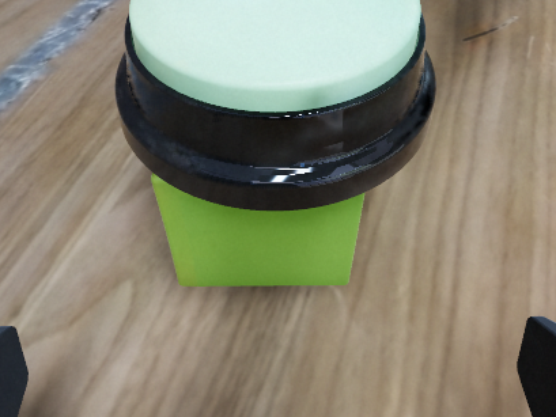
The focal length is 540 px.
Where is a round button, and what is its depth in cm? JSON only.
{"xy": [332, 25], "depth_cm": 12.2}
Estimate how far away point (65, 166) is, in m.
0.21
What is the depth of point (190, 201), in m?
0.14
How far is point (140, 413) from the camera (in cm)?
14.9
